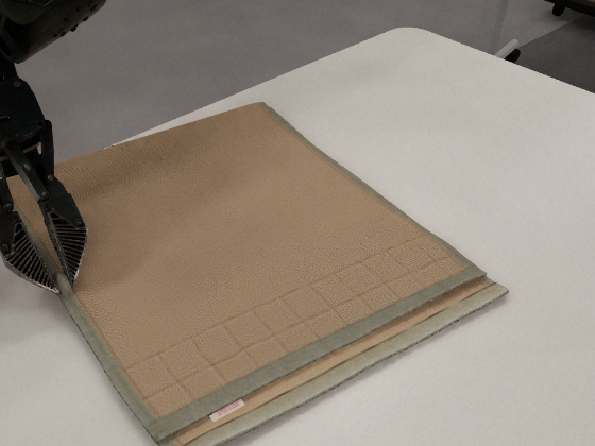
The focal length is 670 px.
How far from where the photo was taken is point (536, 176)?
0.754 metres

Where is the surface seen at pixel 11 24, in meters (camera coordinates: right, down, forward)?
(-0.234, -0.160, 0.560)

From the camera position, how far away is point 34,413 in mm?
483

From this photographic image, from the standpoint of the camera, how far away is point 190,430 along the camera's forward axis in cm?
47.1

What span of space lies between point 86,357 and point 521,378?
0.348m

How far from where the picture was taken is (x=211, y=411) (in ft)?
1.574

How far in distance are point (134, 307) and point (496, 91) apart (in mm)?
584

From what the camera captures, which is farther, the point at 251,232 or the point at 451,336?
the point at 251,232

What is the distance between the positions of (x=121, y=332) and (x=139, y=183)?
0.212m

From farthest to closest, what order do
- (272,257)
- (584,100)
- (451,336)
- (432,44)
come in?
(432,44) > (584,100) > (272,257) > (451,336)

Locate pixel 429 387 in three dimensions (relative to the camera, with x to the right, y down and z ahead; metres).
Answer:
(0.103, 0.128, 0.514)

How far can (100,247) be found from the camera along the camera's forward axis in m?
0.623

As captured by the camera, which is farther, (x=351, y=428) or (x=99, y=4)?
(x=99, y=4)

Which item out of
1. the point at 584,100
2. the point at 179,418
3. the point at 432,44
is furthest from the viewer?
the point at 432,44

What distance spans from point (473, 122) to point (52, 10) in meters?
0.504

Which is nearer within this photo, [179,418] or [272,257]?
[179,418]

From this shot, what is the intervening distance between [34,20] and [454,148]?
1.537 ft

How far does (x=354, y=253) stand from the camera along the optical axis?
62.7 cm

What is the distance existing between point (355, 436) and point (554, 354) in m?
0.188

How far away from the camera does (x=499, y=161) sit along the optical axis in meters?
0.776

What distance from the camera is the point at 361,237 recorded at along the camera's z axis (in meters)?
0.646

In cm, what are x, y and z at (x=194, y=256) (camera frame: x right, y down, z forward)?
(-9.5, 3.2, 61.5)

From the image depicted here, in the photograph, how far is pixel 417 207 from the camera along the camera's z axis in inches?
27.67
